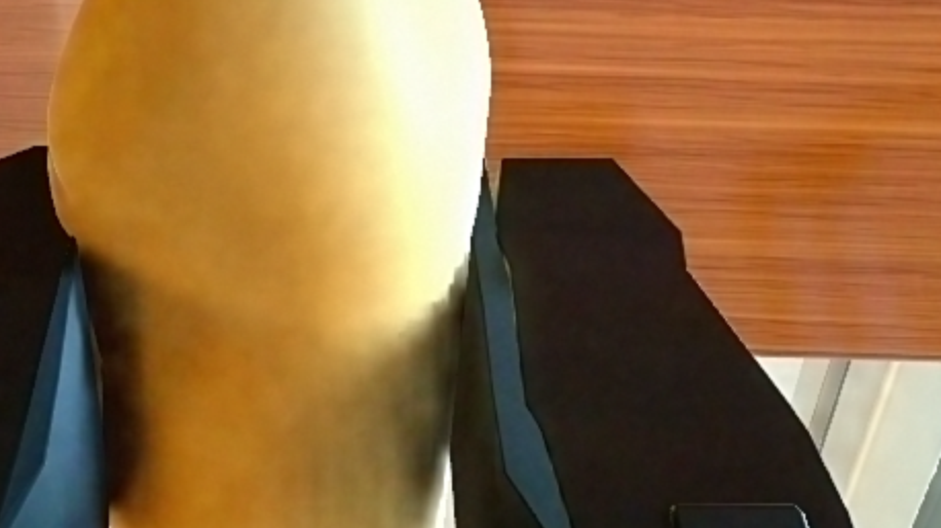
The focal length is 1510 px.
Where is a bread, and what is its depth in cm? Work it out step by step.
Position in the image: (268, 337)
Endpoints: (60, 220), (474, 220)
Size in the image = 474 - 60 = 414 px
Real size ≈ 2.6 cm
Depth = focal length × real size / size in the image = 1510 × 2.6 / 414 = 9.5 cm
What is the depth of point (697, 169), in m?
0.197
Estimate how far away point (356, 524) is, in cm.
10.6
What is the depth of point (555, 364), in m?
0.091
